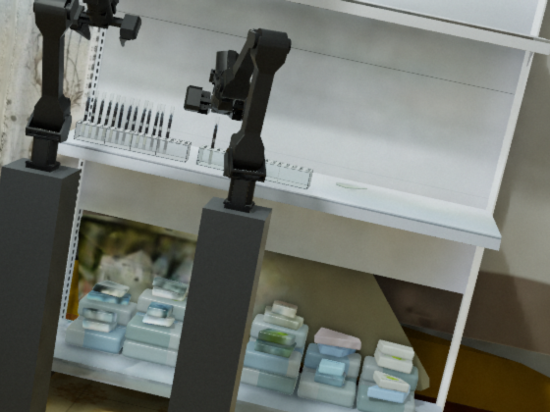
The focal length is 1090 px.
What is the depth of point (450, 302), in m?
3.23
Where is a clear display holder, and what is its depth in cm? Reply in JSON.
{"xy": [100, 134], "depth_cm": 286.1}
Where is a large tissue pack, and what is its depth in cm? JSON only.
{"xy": [307, 386], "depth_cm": 303.9}
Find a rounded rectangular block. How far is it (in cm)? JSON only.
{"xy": [282, 319], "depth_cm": 312.2}
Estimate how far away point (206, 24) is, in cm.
305.9
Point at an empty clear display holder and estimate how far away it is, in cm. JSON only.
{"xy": [288, 175], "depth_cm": 283.6}
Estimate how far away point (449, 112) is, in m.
3.04
